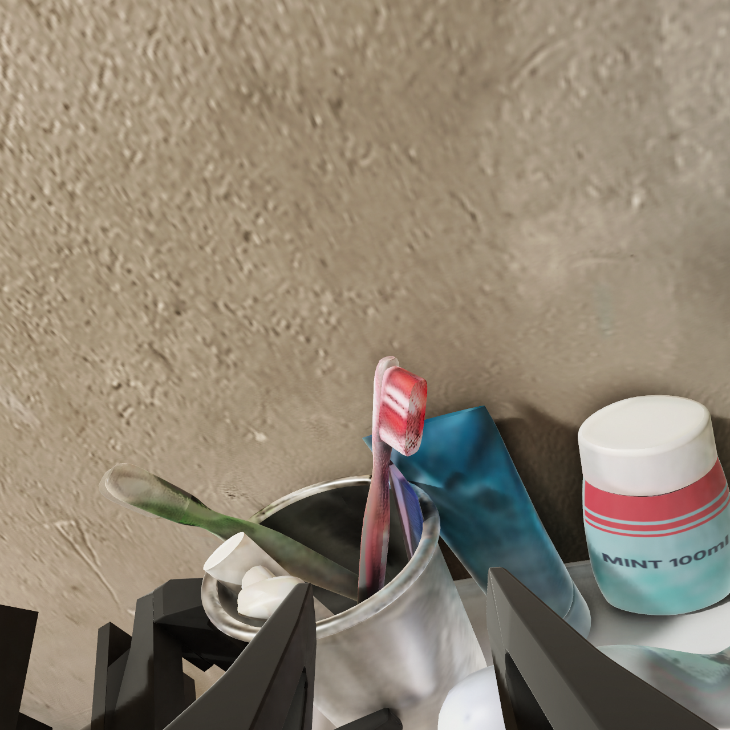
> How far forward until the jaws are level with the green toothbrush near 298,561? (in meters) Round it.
0.09 m.
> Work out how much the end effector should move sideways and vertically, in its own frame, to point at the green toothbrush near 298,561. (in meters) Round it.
Left: 0.03 m, down: 0.06 m.
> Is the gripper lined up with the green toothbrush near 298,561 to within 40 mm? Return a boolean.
False
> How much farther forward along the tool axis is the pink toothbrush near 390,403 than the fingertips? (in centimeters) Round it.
6 cm.
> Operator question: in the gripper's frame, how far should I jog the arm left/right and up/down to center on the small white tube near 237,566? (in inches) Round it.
Left: 2 in, down: 2 in.
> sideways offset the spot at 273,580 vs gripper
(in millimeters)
Left: 37 mm.
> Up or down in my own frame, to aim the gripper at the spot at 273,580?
Down.
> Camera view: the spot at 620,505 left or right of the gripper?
Right.
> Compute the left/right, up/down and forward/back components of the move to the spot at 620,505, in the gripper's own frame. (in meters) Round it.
Right: 0.08 m, down: 0.03 m, forward: 0.07 m.
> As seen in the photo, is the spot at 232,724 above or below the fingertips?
Below.
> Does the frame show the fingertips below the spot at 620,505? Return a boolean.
True.
